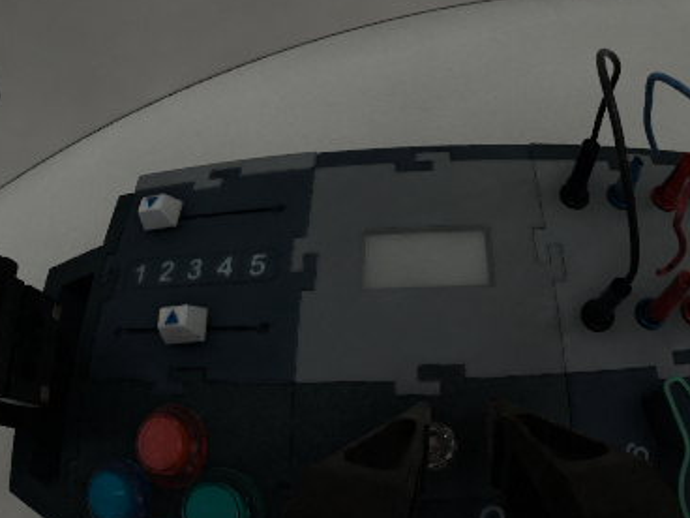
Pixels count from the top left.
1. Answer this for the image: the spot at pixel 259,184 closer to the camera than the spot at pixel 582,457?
Nope
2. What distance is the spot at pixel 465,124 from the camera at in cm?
Roughly 32.8 centimetres
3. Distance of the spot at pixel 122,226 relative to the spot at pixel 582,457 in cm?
Roughly 22.2 centimetres
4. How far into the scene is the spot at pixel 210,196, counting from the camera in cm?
Roughly 21.9 centimetres
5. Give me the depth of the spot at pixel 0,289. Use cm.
Roughly 11.1 centimetres
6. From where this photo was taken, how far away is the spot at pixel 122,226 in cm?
Roughly 22.3 centimetres
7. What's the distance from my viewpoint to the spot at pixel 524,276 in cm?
Roughly 17.1 centimetres
